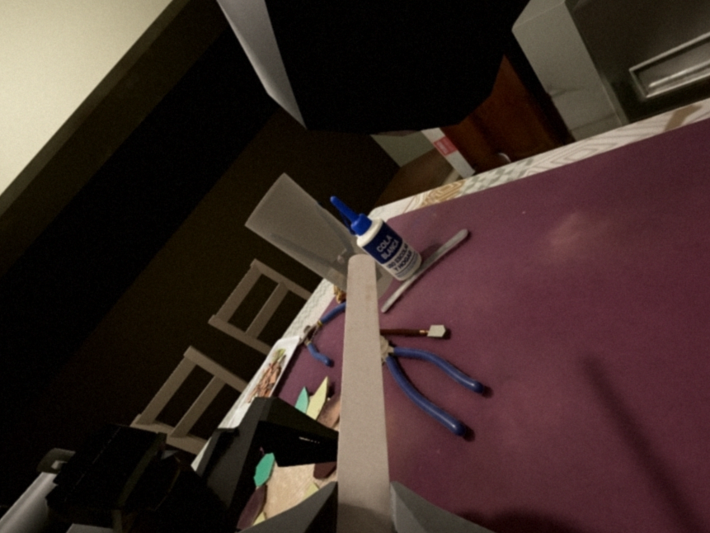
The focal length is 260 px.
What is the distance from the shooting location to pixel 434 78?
0.023m

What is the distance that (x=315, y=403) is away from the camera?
39.9cm

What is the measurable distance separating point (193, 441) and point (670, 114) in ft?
5.971

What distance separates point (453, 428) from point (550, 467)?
67 mm

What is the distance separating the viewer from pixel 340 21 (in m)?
0.025

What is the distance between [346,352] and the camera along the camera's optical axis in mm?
134

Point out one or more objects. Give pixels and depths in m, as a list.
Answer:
- white foam tray [289, 345]: 0.698 m
- blue handled pliers [429, 409]: 0.236 m
- white glue bottle [392, 245]: 0.409 m
- grey curved file [448, 246]: 0.393 m

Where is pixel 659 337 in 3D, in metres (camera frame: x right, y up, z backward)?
(0.192, -0.046, -0.157)

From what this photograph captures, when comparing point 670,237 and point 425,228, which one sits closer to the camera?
point 670,237

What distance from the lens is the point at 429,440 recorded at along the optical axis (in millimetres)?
233

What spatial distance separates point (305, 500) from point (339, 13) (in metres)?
0.092

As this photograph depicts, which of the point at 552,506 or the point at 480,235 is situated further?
the point at 480,235

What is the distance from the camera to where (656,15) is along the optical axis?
0.817 meters

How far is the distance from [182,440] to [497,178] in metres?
1.690

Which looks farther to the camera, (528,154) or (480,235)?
(528,154)

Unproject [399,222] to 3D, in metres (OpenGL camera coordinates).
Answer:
(0.109, 0.100, -0.623)

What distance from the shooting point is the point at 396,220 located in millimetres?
647

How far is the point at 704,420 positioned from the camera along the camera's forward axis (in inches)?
4.92
